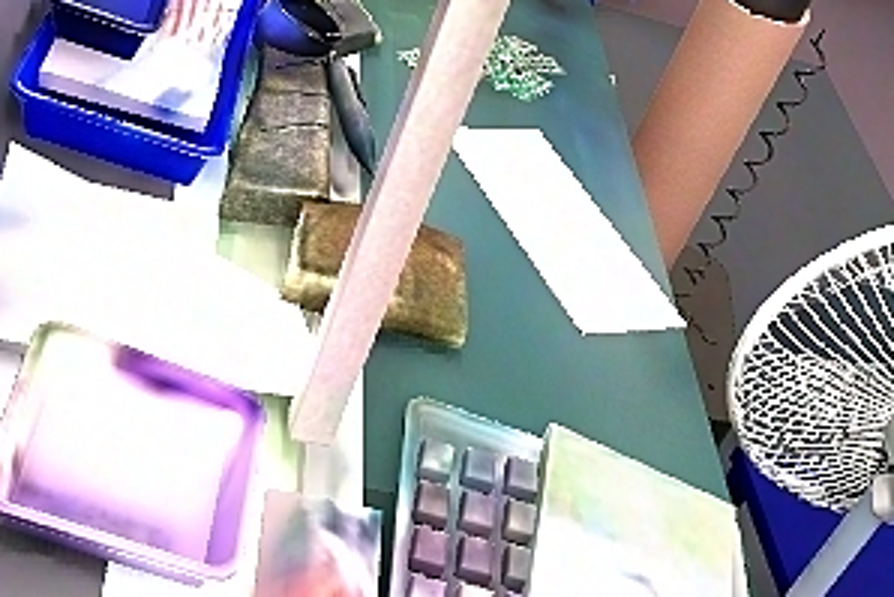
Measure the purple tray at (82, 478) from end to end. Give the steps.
Actual size ≈ 21.1 cm
Endpoints: (3, 412), (251, 505)
Apparent size = √((251 − 3)² + (505 − 412)²) = 265 px
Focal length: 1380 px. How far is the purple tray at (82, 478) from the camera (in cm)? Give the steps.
Distance from the camera = focal length × actual size ÷ apparent size = 1380 × 21.1 ÷ 265 = 109.9 cm
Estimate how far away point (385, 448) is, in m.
1.271
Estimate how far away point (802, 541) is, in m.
1.818
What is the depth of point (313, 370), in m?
1.194
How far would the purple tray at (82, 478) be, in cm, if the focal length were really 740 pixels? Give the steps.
Distance from the camera = focal length × actual size ÷ apparent size = 740 × 21.1 ÷ 265 = 58.9 cm
